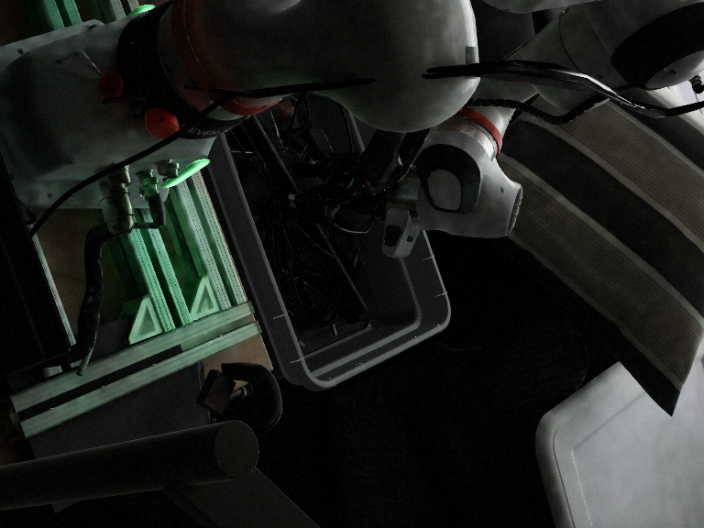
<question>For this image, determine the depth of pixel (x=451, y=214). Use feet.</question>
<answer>4.1 feet</answer>
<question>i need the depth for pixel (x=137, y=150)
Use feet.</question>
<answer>2.6 feet</answer>
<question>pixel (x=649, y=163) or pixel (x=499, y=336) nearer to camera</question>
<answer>Pixel (x=649, y=163)</answer>
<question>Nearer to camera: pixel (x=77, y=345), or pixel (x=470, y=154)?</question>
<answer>Pixel (x=77, y=345)</answer>
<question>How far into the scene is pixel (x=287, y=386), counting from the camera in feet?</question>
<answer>4.7 feet</answer>
